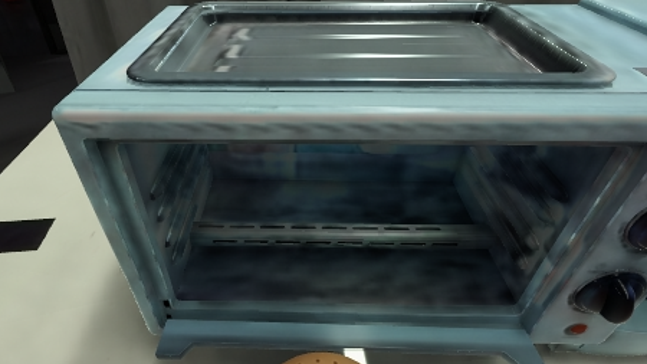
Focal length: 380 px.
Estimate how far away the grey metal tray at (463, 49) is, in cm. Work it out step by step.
Actual span: about 22.8 cm
Edges: (152, 42), (567, 42)
Span in the image = 567 - 152 = 415 px
Distance = focal length * actual span / span in the image = 380 * 22.8 / 415 = 20.9 cm
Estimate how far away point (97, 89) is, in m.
0.169
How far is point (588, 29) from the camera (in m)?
0.235
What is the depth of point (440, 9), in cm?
27.5
